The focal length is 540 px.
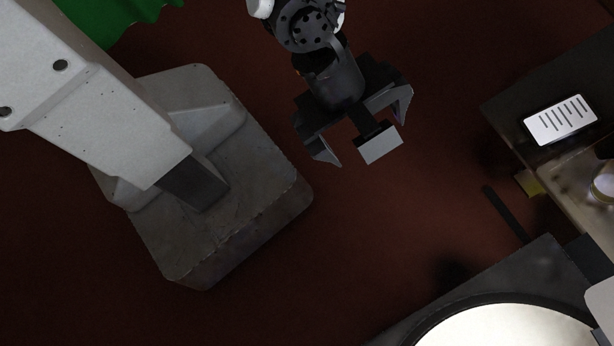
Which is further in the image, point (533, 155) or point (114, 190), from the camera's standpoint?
point (114, 190)

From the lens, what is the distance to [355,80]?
1.884 ft

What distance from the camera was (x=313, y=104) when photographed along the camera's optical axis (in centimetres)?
61.4

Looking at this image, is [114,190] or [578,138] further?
[114,190]

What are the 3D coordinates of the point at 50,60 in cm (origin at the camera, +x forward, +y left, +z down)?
(87.2, 41.2, -18.1)

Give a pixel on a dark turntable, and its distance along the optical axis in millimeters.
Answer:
[534,274], 668 millimeters

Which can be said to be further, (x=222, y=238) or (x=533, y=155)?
(x=222, y=238)

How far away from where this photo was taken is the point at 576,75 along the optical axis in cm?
108.9

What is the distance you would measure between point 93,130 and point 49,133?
0.09m

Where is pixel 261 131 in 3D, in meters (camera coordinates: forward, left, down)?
(1.668, 0.141, -0.126)

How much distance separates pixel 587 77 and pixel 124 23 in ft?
6.02

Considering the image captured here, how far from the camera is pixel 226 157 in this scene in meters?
1.67

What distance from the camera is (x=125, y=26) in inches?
89.93

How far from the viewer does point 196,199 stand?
5.107 ft

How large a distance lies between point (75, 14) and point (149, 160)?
111.2 cm

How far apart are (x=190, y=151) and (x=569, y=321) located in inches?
38.09

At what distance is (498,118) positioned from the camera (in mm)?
1104

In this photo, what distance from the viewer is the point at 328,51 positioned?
0.55 metres
